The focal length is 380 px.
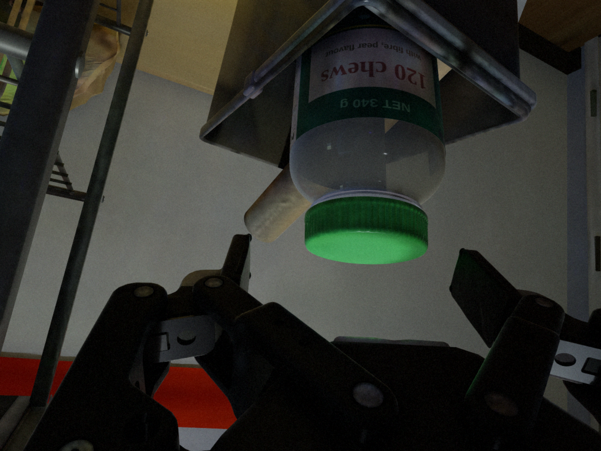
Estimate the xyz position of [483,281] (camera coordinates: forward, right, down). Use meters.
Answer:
(0.138, 0.067, 0.020)

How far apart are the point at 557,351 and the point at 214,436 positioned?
0.916 meters

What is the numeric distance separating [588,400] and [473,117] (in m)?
0.205

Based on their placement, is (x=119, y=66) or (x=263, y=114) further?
(x=119, y=66)

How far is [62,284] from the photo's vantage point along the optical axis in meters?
0.360

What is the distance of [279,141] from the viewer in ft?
1.260

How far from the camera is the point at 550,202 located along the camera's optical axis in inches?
58.36

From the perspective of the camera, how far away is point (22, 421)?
1.003ft

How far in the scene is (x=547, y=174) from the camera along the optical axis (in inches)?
58.98

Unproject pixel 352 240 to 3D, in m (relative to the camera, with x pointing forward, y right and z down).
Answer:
(0.177, 0.024, 0.007)

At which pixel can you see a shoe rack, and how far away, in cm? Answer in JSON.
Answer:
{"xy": [50, 92], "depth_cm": 12.7}

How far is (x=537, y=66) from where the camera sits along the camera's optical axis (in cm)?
156.6

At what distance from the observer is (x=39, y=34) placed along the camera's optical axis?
5.02 inches

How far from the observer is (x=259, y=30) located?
0.906 feet

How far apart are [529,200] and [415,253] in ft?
4.883

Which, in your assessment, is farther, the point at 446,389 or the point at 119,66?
the point at 119,66

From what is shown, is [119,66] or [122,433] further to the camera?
[119,66]

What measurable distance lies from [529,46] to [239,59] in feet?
5.608
